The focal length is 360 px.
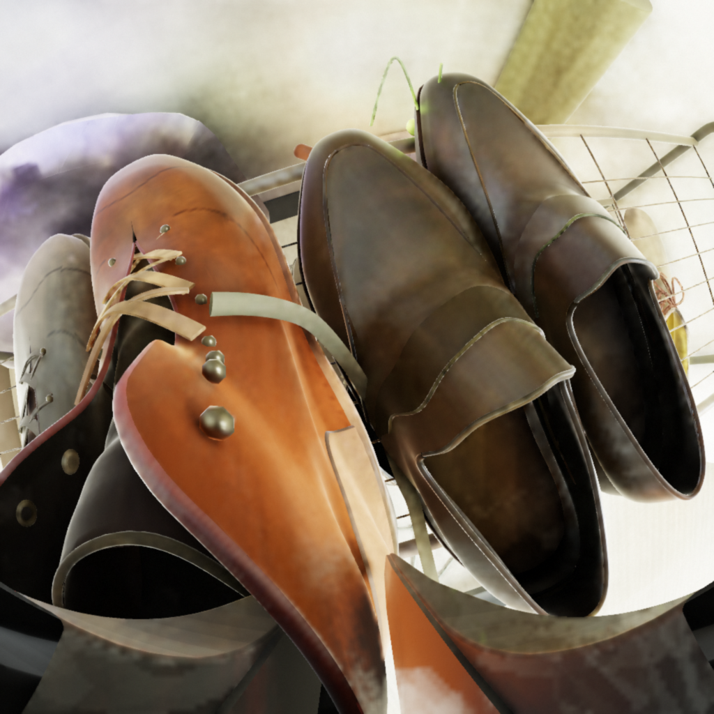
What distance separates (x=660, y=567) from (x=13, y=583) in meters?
1.376

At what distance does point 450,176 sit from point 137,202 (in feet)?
0.569

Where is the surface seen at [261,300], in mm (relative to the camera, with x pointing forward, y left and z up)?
(113, 31, 18)

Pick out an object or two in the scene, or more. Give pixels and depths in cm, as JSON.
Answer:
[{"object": "dark loafer", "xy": [437, 304], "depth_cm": 15.1}, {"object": "shoe rack", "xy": [673, 154], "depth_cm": 29.9}]

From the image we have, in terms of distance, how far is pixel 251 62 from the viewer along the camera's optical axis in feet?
1.076

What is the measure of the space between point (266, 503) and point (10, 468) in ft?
0.237

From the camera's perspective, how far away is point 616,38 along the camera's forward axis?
9.46 inches

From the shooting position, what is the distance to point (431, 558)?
172 mm

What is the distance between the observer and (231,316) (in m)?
0.112

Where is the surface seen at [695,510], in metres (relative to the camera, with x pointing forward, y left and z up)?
(0.733, -1.088, -0.492)

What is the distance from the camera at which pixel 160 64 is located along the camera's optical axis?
275 mm

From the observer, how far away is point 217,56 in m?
0.300

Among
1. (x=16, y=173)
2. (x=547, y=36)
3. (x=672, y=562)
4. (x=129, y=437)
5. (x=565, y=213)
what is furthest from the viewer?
(x=672, y=562)

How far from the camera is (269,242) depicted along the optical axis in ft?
0.567

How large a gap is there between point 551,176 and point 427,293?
11.8cm

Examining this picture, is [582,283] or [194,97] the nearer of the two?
[582,283]

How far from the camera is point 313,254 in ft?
0.622

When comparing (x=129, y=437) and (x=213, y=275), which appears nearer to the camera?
(x=129, y=437)
